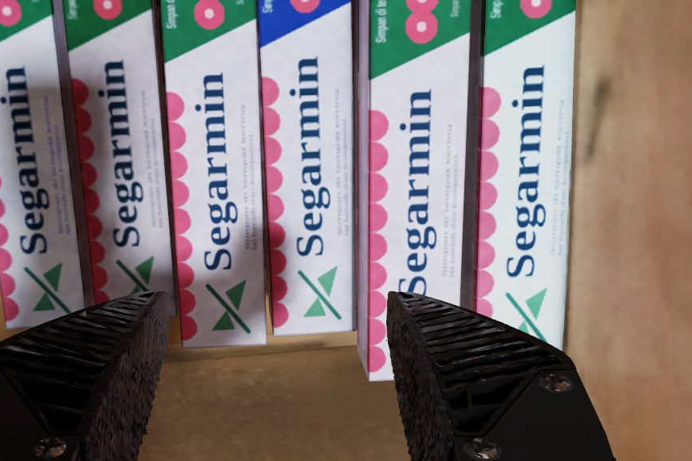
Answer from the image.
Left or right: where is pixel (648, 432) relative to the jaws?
right
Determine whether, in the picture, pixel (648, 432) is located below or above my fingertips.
below
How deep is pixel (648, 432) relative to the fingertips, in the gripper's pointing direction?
approximately 10.4 cm
